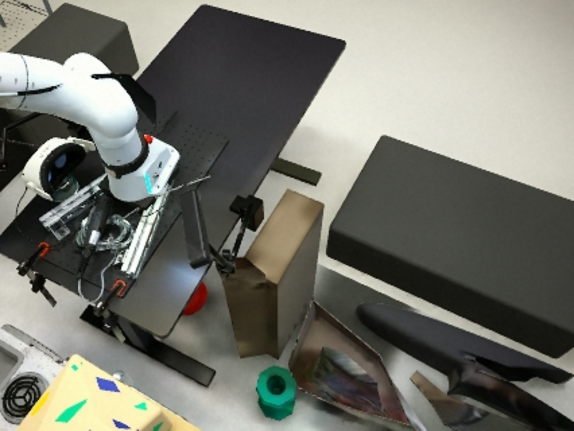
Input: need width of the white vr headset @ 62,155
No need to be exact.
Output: The breadth of the white vr headset @ 62,155 is about 11 centimeters.
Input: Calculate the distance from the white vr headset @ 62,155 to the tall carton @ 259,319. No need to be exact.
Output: The Euclidean distance from the white vr headset @ 62,155 to the tall carton @ 259,319 measures 78 centimeters.
